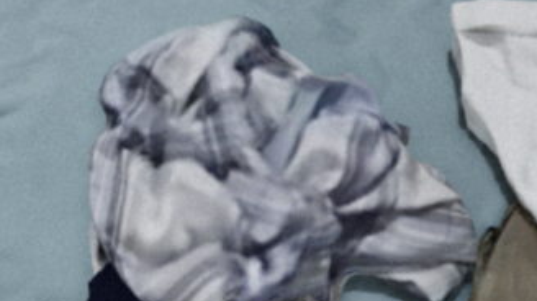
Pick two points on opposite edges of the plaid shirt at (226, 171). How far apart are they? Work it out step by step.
True span ≈ 21.7 cm
Opposite edges: (88, 186), (409, 153)
Span in the image = sqrt((409 - 88)^2 + (186 - 153)^2) = 323 px
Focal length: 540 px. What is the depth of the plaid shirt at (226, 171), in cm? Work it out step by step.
Distance from the camera = focal length * true span / span in the image = 540 * 21.7 / 323 = 36.3 cm
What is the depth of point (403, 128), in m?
0.390
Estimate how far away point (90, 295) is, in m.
0.342
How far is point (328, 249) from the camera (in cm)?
34.9
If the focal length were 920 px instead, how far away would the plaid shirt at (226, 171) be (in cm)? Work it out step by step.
Distance from the camera = focal length * true span / span in the image = 920 * 21.7 / 323 = 61.8 cm
